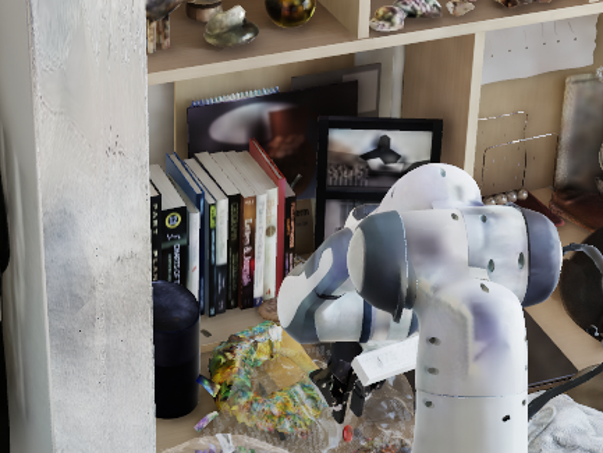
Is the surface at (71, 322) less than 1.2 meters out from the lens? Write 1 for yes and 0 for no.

0

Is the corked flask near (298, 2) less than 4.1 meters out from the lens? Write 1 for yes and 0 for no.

1

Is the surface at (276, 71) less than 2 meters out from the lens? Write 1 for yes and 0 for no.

0

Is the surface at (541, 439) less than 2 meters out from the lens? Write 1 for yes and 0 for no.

0

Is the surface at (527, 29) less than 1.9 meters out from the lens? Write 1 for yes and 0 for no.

0

